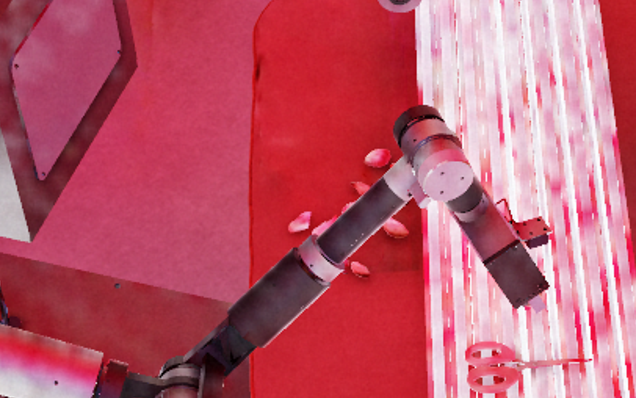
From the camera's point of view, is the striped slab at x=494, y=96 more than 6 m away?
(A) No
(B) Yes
(A) No

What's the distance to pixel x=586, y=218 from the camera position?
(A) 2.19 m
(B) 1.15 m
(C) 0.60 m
(A) 2.19 m

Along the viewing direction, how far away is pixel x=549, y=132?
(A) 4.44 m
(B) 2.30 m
(B) 2.30 m

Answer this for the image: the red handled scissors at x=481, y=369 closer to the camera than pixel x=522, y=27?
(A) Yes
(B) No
(A) Yes

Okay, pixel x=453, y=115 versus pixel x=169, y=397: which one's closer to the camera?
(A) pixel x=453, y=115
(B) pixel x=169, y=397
(B) pixel x=169, y=397

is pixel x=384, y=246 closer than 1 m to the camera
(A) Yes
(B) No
(B) No

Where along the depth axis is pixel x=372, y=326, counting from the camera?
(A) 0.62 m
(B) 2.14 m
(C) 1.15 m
(B) 2.14 m

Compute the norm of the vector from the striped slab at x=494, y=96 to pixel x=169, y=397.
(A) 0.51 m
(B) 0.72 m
(B) 0.72 m

